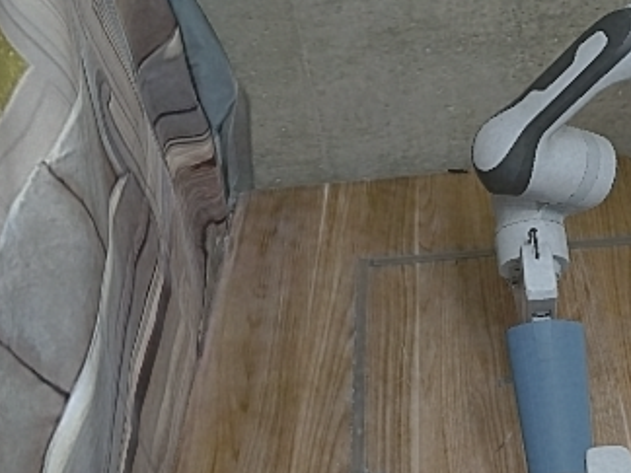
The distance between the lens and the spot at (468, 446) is 1.21 metres.
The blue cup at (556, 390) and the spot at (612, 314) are 0.42 metres apart.
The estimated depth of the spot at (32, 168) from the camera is 0.93 metres.
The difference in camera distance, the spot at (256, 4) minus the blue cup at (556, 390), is 0.51 metres.
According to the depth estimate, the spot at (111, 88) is 1.19 metres from the camera.
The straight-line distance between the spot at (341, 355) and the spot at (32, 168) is 0.61 metres.
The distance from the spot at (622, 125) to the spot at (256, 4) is 0.67 metres.
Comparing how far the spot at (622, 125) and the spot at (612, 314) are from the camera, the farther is the spot at (622, 125).
